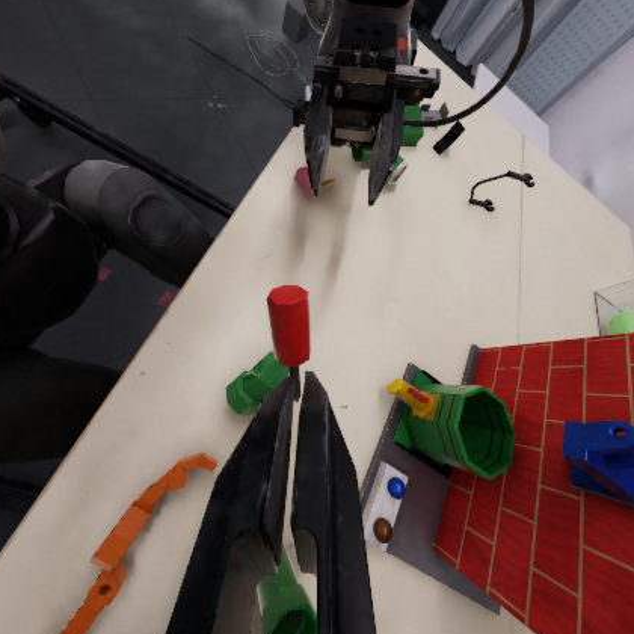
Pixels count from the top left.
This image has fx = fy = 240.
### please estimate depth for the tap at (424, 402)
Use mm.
about 203mm

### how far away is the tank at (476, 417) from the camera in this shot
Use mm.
about 226mm

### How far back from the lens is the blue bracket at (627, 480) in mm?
about 135mm

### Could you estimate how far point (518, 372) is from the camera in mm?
about 240mm

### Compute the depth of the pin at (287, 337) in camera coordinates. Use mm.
about 80mm

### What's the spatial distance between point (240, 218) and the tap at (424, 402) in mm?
about 236mm

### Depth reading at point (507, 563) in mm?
about 173mm

